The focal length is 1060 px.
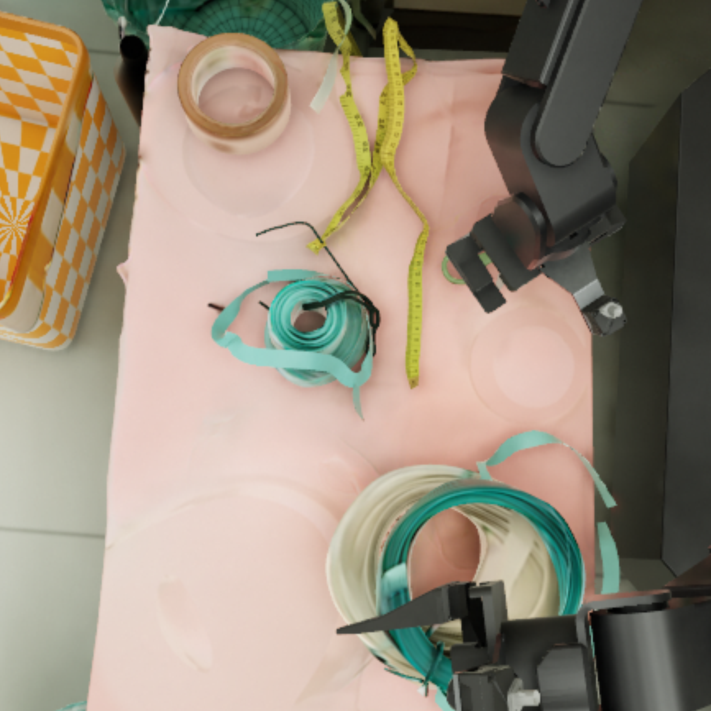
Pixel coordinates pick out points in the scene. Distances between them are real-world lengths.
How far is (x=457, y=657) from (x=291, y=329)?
41.2 centimetres

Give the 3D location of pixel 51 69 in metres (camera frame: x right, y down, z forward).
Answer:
(-0.330, -0.311, 1.187)

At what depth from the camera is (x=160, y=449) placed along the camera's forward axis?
3.221 feet

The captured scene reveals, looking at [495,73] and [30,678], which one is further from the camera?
[30,678]

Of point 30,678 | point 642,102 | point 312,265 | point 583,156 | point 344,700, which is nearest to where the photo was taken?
point 583,156

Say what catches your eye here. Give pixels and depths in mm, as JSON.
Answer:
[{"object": "turquoise strip", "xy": [288, 355], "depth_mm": 924}, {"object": "large teal strip coil", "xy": [572, 600], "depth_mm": 844}, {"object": "yellow measuring tape", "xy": [394, 128], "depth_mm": 1023}, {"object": "brown tape roll", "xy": [224, 138], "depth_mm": 992}, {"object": "cream strip coil", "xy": [362, 544], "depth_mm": 894}]

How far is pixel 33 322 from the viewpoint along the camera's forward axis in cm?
113.9

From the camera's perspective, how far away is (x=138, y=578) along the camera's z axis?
0.961 meters

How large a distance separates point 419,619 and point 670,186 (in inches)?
26.11

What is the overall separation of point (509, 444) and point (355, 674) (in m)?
0.248

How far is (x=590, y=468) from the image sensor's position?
96.8 cm

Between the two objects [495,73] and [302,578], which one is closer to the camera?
[302,578]

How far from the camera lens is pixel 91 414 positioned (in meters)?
1.288

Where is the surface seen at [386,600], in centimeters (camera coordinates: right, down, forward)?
(2.5, 19.9, 86.3)

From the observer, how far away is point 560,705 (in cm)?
58.4

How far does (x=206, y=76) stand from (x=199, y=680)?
0.562 metres

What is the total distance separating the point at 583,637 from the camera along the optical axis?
0.588 m

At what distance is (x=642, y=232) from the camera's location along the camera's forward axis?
1204mm
